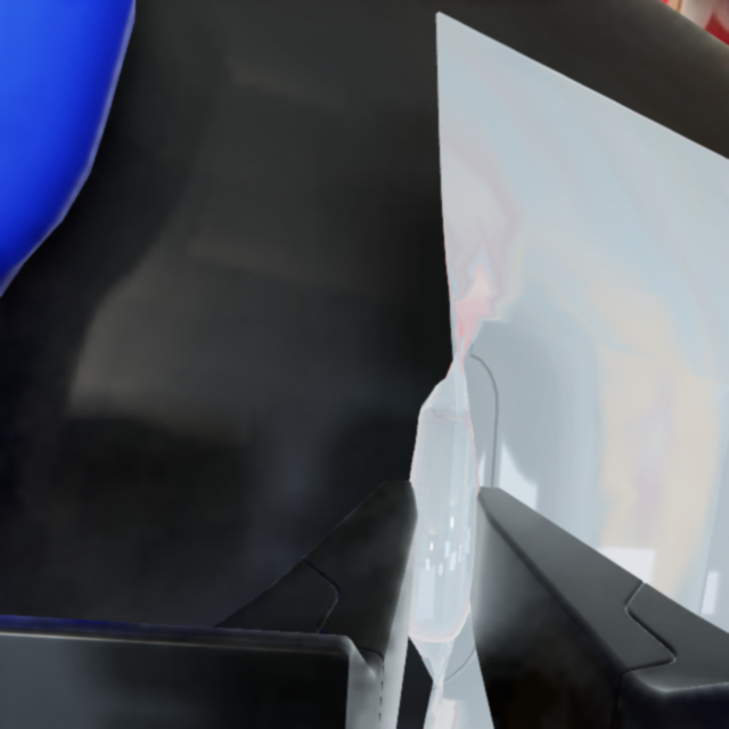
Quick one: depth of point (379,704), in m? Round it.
0.06 m.
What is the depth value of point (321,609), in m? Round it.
0.06 m.
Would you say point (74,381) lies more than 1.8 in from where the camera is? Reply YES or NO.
YES.
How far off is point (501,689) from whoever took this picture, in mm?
85 mm.
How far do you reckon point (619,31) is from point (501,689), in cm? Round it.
15 cm.
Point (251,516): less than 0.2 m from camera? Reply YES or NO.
YES.
